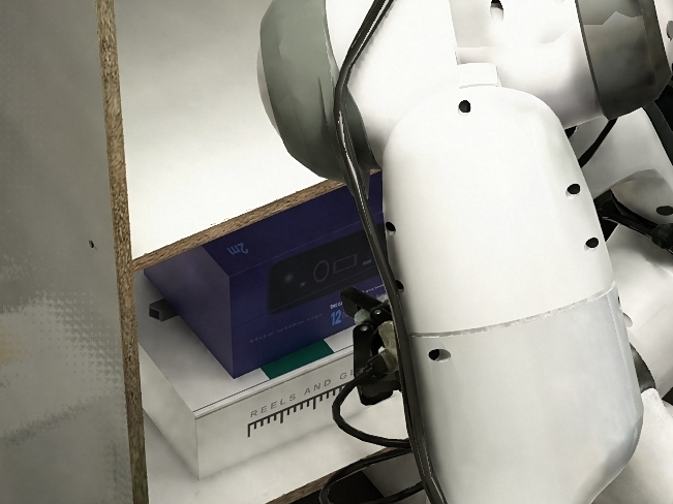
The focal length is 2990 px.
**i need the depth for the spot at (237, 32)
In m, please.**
~2.19 m

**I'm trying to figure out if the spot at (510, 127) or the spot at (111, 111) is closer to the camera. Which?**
The spot at (510, 127)

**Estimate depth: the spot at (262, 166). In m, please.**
~2.08 m

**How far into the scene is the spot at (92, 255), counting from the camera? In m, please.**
~2.04 m

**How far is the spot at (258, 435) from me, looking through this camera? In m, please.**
~2.27 m

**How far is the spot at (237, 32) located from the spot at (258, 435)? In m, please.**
~0.31 m

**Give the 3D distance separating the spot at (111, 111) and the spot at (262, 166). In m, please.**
~0.19 m

